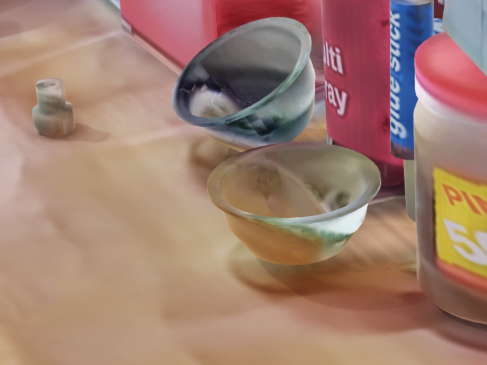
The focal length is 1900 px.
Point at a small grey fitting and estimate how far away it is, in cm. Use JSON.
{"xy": [51, 103], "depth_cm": 102.1}
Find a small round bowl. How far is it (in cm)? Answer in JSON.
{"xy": [289, 181], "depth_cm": 91.4}
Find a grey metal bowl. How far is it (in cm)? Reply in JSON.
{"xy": [258, 76], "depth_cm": 101.6}
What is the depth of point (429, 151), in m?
0.80
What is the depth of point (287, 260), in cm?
86.8
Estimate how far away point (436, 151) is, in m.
0.80
